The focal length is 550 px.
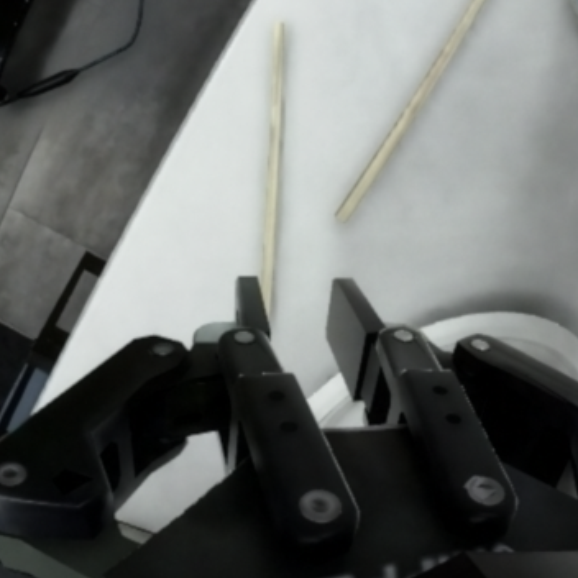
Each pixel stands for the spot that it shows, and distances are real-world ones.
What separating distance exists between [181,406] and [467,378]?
6.6cm

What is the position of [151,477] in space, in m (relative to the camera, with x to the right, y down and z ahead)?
(-0.077, 0.111, 0.303)

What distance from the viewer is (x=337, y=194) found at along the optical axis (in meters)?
0.25

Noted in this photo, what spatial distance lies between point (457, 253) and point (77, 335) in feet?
0.64

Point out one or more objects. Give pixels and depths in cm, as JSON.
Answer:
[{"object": "wooden chopstick", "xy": [265, 279], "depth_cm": 25.7}]

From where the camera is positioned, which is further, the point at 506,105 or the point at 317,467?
the point at 506,105

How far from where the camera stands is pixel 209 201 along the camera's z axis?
0.794ft

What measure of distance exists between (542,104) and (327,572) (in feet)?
0.82

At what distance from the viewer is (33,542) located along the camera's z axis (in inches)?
2.87

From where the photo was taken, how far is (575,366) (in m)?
0.29

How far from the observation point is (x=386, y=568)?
70 mm

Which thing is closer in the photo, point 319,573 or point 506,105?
point 319,573

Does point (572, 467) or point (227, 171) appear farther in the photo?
point (227, 171)

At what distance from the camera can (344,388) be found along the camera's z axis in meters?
0.27

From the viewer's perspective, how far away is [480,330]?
0.27m

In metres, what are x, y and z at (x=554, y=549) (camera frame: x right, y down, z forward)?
(0.042, 0.040, 0.073)

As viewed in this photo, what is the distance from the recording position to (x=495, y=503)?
0.07 m

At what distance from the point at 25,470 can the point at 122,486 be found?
31 mm
